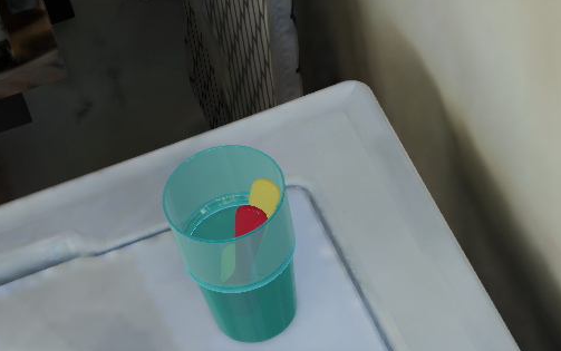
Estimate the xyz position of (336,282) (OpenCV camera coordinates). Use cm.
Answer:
(4.2, 8.1, 129.8)

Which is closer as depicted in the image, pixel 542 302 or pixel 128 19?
pixel 542 302

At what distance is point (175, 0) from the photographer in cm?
289.4

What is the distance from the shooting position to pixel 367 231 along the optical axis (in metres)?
1.33

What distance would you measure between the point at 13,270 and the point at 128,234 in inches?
3.79

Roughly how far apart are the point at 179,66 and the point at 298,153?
4.664 ft

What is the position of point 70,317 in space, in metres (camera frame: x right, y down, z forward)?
(-0.161, 0.109, 1.313)

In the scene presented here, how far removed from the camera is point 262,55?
5.546 feet

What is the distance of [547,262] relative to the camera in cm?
130.9

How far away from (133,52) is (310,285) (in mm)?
1574

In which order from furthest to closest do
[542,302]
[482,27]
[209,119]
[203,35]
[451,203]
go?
[209,119], [203,35], [451,203], [542,302], [482,27]

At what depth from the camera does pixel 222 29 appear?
73.22 inches

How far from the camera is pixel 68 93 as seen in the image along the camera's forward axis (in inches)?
109.57

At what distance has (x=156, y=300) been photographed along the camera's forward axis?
1.31 metres

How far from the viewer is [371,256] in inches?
51.55

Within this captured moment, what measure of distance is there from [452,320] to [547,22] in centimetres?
26.2

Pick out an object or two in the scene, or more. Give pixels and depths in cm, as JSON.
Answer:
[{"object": "green cup", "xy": [237, 288], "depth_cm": 120.2}]

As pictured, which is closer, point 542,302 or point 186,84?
point 542,302
